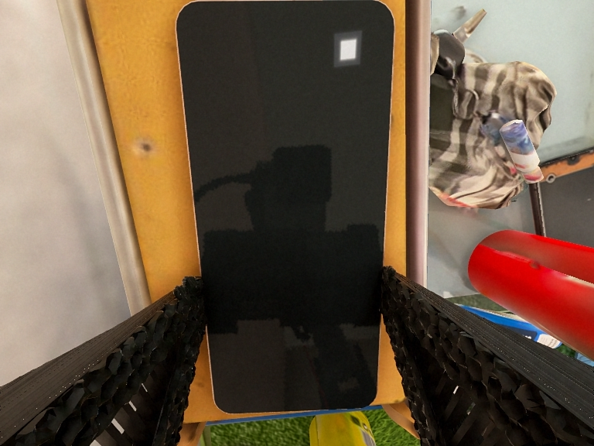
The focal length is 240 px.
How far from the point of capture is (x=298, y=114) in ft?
0.27

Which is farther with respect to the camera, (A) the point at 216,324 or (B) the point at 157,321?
(A) the point at 216,324

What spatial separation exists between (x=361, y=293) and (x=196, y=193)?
75mm

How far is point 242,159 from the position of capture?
8.5cm

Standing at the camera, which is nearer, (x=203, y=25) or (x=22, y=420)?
(x=22, y=420)

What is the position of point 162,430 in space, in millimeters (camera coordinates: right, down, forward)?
(-37, 57, 66)

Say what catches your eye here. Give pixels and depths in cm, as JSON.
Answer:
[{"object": "smartphone", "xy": [278, 276], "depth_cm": 9.4}, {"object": "red tool can", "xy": [553, 283], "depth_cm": 15.2}]

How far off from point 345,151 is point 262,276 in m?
0.06

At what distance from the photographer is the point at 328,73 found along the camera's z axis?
81 mm

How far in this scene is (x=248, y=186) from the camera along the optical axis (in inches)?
3.43

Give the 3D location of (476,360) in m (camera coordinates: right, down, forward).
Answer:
(0.037, 0.028, 0.048)

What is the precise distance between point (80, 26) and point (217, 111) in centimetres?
5.9

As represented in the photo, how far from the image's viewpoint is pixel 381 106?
83 mm

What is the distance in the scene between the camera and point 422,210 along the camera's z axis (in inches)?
3.89

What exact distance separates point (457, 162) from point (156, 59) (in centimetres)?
20.4

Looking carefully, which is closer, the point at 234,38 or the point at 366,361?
the point at 234,38

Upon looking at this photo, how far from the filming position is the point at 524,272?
0.558 feet

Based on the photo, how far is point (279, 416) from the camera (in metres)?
0.15
